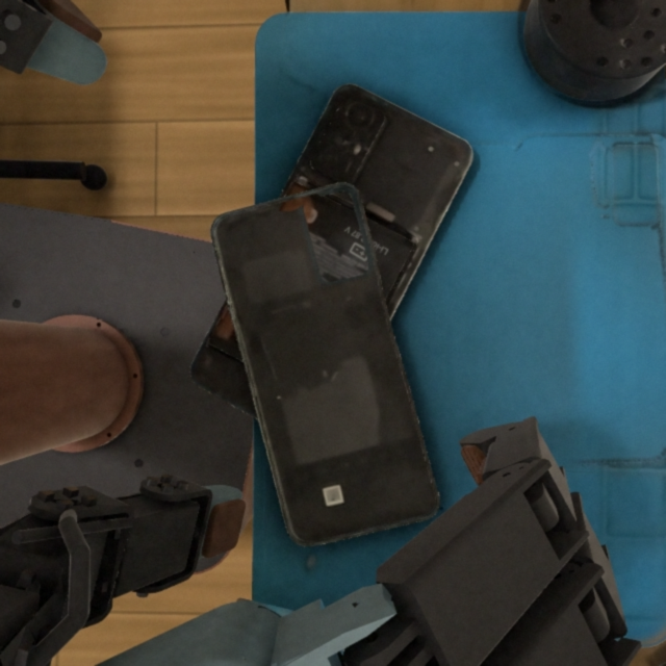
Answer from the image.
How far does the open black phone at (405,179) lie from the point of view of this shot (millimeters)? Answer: 250
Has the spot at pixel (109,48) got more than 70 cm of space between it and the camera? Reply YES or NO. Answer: YES.
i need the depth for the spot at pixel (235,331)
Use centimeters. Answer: 24.6
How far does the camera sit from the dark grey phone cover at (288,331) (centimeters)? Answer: 24.8
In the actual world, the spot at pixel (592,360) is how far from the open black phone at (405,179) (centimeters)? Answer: 12.5
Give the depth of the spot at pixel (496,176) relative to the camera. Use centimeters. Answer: 25.9
